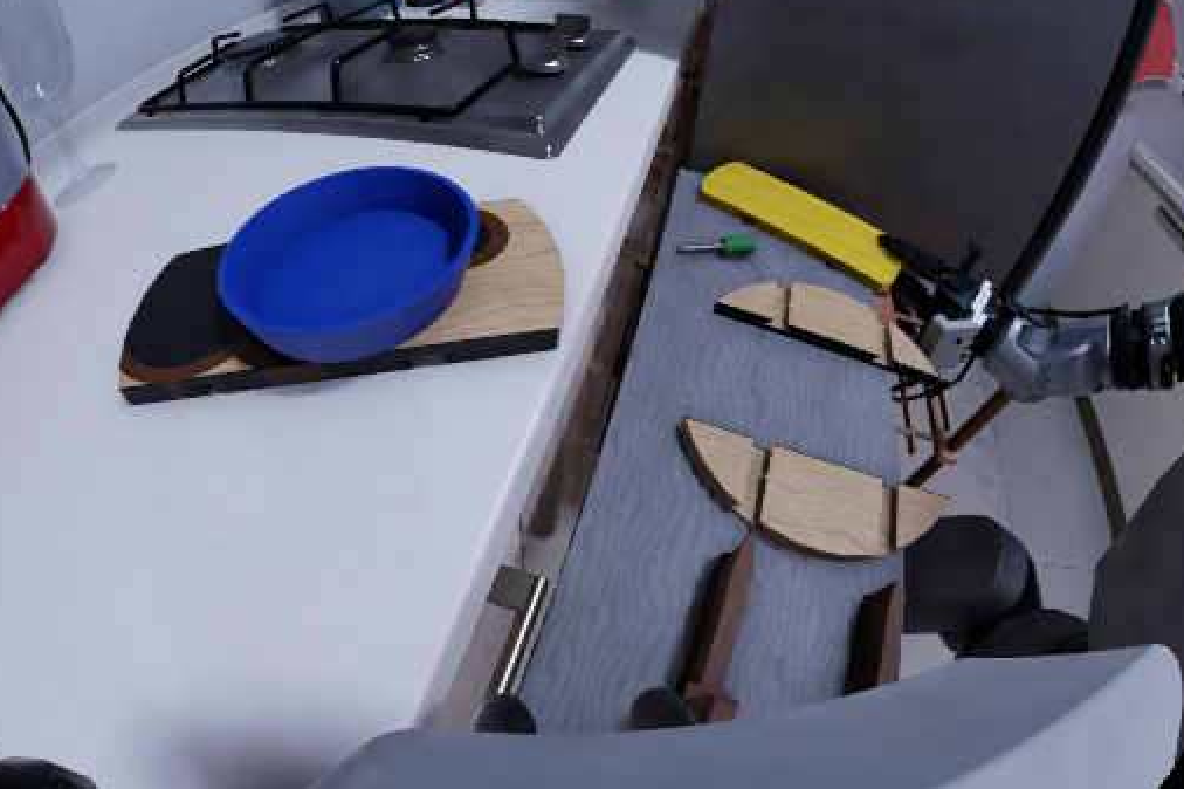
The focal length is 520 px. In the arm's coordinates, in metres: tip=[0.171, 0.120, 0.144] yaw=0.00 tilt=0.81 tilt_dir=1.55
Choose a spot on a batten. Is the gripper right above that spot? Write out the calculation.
Batten: pixel (705, 682)
Spot straight below the gripper: (564, 715)
Error right in the picture ≈ 0.056 m
Error up in the picture ≈ 0.009 m
Picture right, in the arm's axes = (cos(yaw), sin(yaw)) = (cos(0.00), sin(0.00)) = (1.000, 0.000)
Picture up, in the arm's axes = (-sin(yaw), cos(yaw)) = (0.000, 1.000)
Move = error right · picture right + error up · picture up = 0.056 · (1.000, 0.000) + 0.009 · (0.000, 1.000) = (0.056, 0.009) m
New position = tip + move = (0.171, 0.120) + (0.056, 0.009) = (0.227, 0.129) m
Length of the move = √(0.056² + 0.009²) = 0.057 m
Lined up (within 0.02 m)? 0.057 ≥ 0.02, so no
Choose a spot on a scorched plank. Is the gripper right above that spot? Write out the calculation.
Scorched plank: pixel (181, 303)
Spot straight below the gripper: (564, 715)
Error right in the picture ≈ -0.172 m
Error up in the picture ≈ 0.139 m
Picture right, in the arm's axes = (cos(yaw), sin(yaw)) = (cos(0.00), sin(0.00)) = (1.000, 0.000)
Picture up, in the arm's axes = (-sin(yaw), cos(yaw)) = (0.000, 1.000)
Move = error right · picture right + error up · picture up = -0.172 · (1.000, 0.000) + 0.139 · (0.000, 1.000) = (-0.172, 0.139) m
New position = tip + move = (0.171, 0.120) + (-0.172, 0.139) = (-0.001, 0.259) m
Length of the move = √((-0.172)² + 0.139²) = 0.221 m
Lined up (within 0.02 m)? 0.221 ≥ 0.02, so no
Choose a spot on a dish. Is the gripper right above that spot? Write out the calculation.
Dish: pixel (410, 254)
Spot straight below the gripper: (564, 715)
Error right in the picture ≈ -0.065 m
Error up in the picture ≈ 0.162 m
Picture right, in the arm's axes = (cos(yaw), sin(yaw)) = (cos(0.00), sin(0.00)) = (1.000, 0.000)
Picture up, in the arm's axes = (-sin(yaw), cos(yaw)) = (0.000, 1.000)
Move = error right · picture right + error up · picture up = -0.065 · (1.000, 0.000) + 0.162 · (0.000, 1.000) = (-0.065, 0.162) m
New position = tip + move = (0.171, 0.120) + (-0.065, 0.162) = (0.106, 0.282) m
Length of the move = √((-0.065)² + 0.162²) = 0.175 m
Lined up (within 0.02 m)? 0.175 ≥ 0.02, so no
